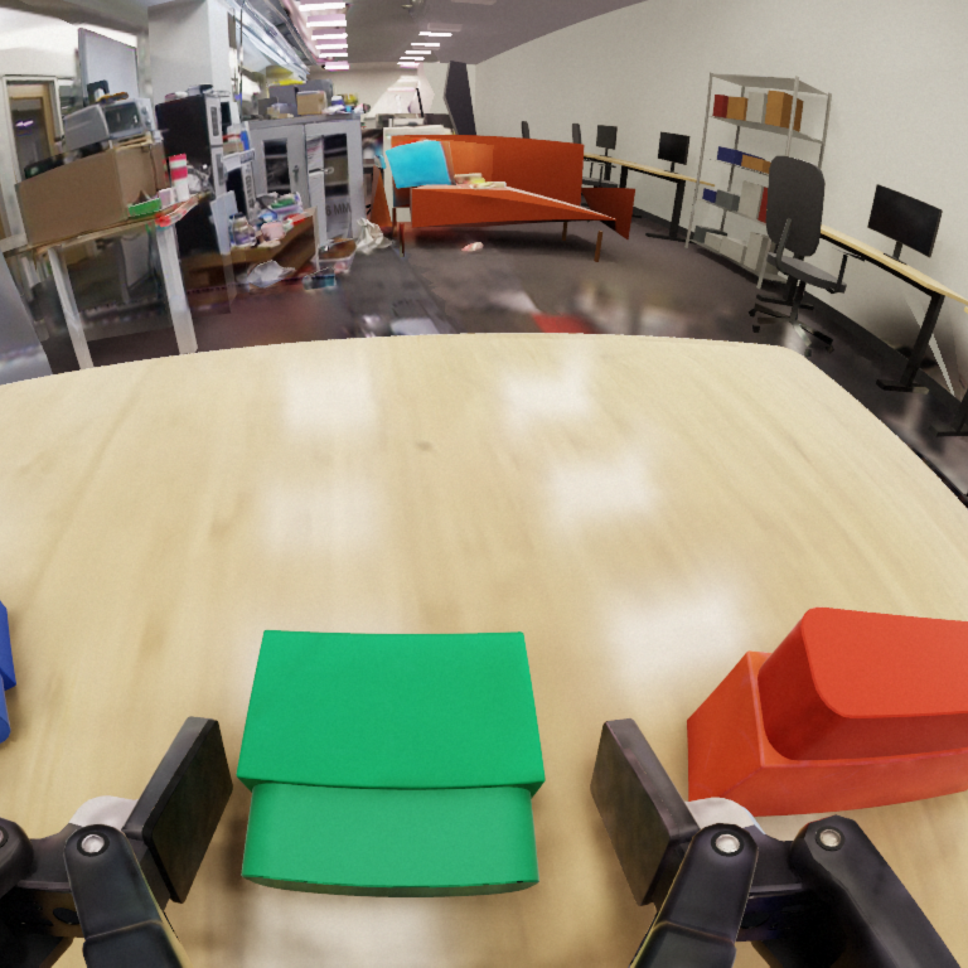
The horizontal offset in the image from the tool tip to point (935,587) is twenty-five centimetres right.
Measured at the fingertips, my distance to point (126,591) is twelve centimetres.
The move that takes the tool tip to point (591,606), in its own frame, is six centimetres right, one centimetre up and five centimetres forward.
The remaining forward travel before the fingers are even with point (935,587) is four centimetres.
